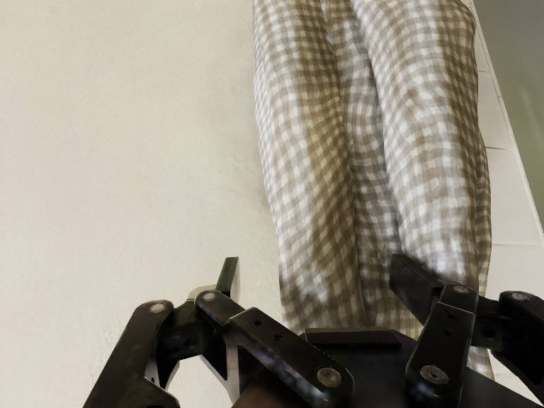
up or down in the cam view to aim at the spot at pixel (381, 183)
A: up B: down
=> A
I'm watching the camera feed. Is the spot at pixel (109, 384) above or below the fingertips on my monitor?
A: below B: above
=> A
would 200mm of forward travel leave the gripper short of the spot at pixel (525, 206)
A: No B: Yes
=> A
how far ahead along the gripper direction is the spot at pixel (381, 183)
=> 13mm
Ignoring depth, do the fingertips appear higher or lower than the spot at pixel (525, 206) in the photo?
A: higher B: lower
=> B
